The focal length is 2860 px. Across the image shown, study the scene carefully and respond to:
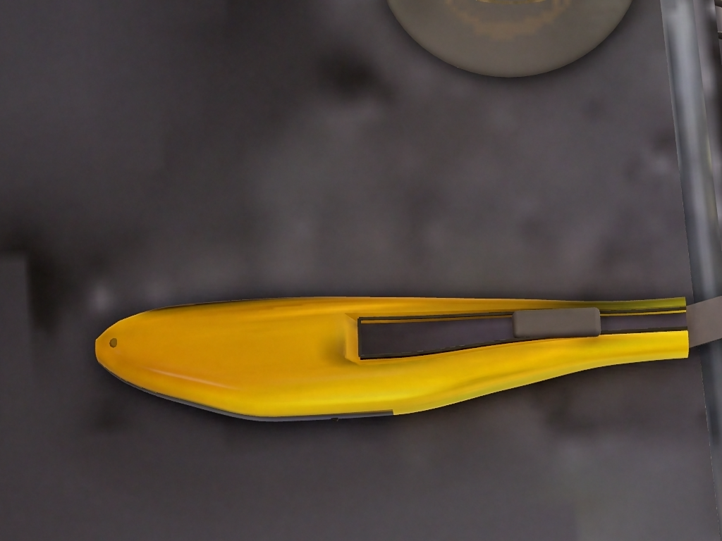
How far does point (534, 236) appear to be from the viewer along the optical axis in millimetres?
605

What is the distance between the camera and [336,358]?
0.583 metres

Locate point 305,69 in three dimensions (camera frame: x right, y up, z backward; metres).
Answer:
(-0.012, 0.043, -0.616)

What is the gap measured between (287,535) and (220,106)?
3.69 inches

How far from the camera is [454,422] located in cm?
59.7

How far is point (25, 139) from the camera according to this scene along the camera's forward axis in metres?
0.615

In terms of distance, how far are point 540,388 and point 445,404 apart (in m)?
0.021

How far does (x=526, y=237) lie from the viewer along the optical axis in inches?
23.84

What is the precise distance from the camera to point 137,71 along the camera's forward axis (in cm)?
61.7

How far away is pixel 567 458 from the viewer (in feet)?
1.952

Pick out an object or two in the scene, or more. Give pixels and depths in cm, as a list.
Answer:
- yellow utility knife (180, 350): 58.7 cm

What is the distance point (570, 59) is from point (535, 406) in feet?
0.246

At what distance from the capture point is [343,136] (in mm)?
612

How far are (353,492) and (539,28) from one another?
103mm

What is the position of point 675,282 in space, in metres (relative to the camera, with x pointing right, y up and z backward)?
(0.066, -0.002, -0.602)
